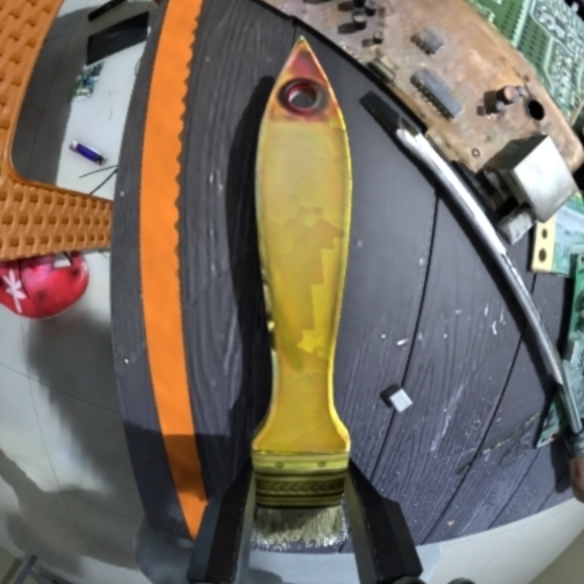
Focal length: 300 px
The orange hacksaw blade at 170,119 has a depth from the camera of 3.5 in.
The alignment correction needed for the orange hacksaw blade at 170,119 in the gripper's frame is 1.9 in left and 5.2 in up.
